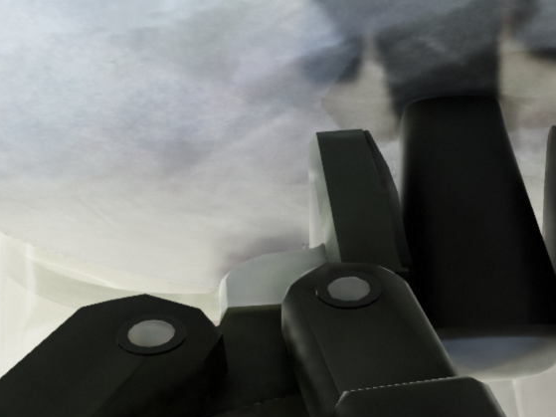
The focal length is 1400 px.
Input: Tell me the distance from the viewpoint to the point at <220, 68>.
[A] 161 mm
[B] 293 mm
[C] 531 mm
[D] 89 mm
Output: A
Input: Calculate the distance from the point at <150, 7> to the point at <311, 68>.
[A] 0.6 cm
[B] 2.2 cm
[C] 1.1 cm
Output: B
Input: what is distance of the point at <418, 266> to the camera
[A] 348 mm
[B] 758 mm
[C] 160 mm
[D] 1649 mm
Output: C
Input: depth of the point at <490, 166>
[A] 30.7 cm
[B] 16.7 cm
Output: B
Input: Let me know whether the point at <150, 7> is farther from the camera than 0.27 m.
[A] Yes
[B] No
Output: B
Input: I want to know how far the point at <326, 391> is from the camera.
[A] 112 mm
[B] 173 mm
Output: A
